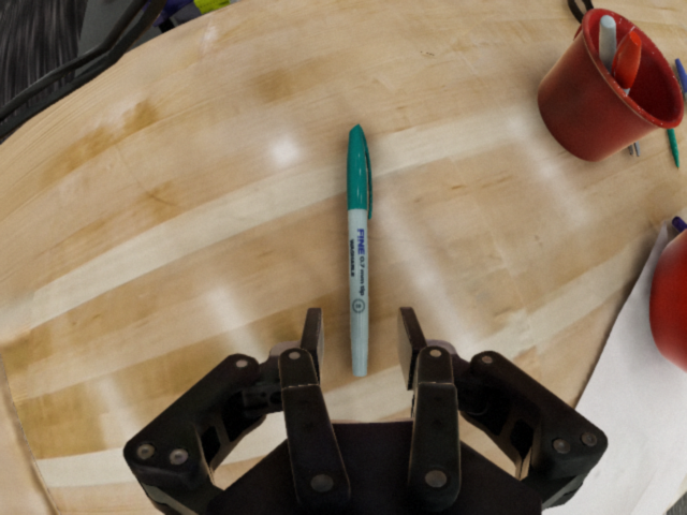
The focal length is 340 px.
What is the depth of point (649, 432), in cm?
17.3
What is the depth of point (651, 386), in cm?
17.9
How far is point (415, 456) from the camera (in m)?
0.070
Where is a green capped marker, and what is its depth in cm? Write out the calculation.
Pixel: (357, 280)
Edge pixels: (357, 209), (360, 376)
Span in the image = √((360 − 357)² + (376 − 209)²) = 167 px
True span ≈ 9.1 cm
Distance = focal length × true span / span in the image = 340 × 9.1 / 167 = 18.5 cm
